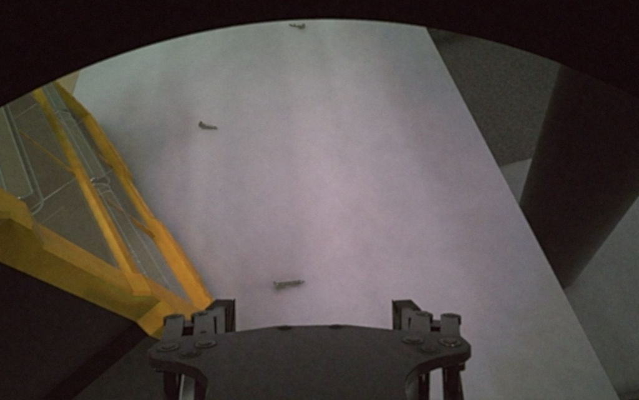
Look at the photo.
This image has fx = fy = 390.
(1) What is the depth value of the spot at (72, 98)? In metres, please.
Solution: 0.470
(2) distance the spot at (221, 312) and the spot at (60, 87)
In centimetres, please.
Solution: 43.4
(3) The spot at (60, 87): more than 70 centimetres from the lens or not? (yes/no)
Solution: No.
